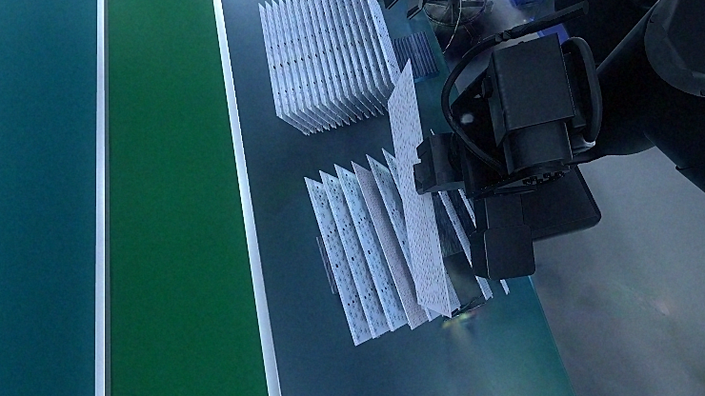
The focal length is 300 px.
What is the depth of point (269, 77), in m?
0.93
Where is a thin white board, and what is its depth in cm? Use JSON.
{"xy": [428, 239], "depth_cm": 44.6}
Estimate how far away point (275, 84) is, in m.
0.77
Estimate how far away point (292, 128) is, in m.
0.87
